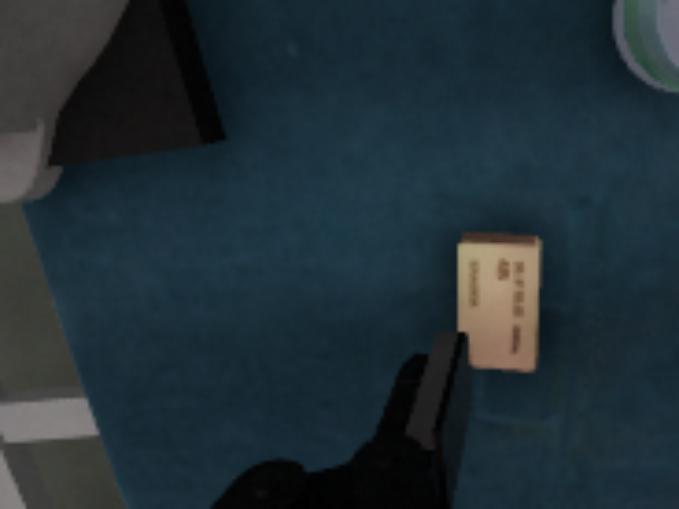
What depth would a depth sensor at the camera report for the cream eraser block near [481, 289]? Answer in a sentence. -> Relative to the camera, the cream eraser block near [481, 289] sits at a depth of 0.190 metres.
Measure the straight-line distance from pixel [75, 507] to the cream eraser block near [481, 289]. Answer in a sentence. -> A string stretched from pixel [75, 507] to the cream eraser block near [481, 289] would measure 1.291 metres.
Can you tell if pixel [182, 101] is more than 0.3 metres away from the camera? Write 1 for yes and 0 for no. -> 0
